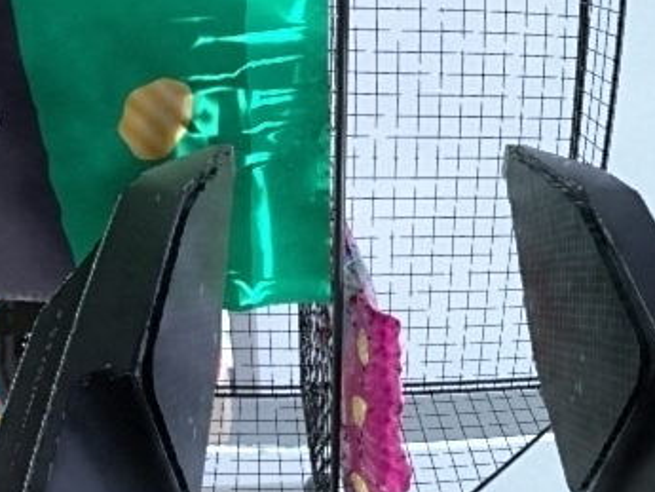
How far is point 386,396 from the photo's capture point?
0.221m

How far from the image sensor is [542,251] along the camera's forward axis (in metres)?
0.086

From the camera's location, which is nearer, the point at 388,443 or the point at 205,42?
the point at 205,42

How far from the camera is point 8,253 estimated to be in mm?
107

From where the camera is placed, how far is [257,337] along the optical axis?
855 mm

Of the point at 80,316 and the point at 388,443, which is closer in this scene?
the point at 80,316

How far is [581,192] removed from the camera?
74 mm

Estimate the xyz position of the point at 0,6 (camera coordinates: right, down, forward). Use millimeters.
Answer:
(-49, -35, 90)

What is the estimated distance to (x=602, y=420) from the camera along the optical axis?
0.214 ft

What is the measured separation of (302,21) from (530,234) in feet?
0.162

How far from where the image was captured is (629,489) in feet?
0.224

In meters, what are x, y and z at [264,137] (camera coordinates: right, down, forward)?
(-0.011, -0.018, 0.113)

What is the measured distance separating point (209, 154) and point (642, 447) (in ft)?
0.220

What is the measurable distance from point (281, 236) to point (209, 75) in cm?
3.0

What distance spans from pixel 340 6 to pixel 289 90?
0.090 metres

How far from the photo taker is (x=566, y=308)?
0.077 m
